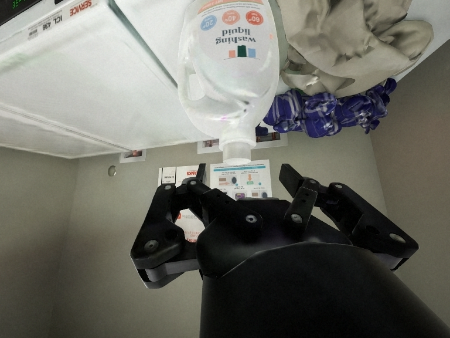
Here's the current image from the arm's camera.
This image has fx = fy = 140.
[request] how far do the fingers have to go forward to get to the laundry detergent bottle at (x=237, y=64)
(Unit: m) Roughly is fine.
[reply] 0.10m
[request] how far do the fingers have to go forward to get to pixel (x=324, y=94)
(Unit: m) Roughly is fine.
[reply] 0.25m
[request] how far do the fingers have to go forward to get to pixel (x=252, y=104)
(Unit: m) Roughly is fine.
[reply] 0.07m
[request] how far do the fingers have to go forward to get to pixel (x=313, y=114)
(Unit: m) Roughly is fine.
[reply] 0.26m
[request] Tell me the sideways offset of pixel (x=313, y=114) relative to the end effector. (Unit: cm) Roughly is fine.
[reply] 25cm right
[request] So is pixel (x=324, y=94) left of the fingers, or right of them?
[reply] right
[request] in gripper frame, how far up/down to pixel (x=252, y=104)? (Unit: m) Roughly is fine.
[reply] 0.07m up
